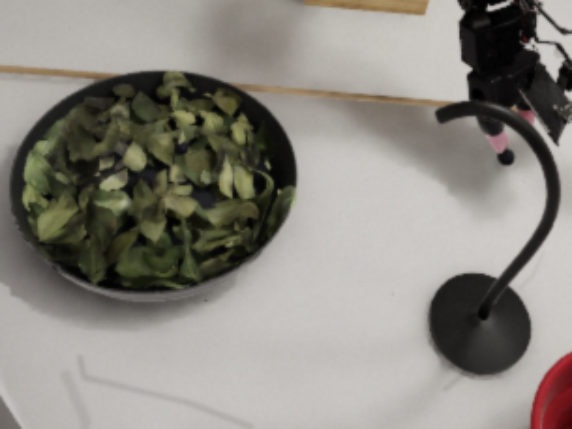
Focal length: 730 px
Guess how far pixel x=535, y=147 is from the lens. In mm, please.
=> approx. 390 millimeters
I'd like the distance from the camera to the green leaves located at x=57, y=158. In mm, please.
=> approx. 636 millimeters
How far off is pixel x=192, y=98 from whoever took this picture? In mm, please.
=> approx. 673 millimeters
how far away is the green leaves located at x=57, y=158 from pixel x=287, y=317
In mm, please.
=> approx. 234 millimeters
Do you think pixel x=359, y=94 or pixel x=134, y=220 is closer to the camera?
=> pixel x=134, y=220
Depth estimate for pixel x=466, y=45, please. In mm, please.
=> approx. 582 millimeters
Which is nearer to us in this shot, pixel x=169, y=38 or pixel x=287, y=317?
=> pixel x=287, y=317
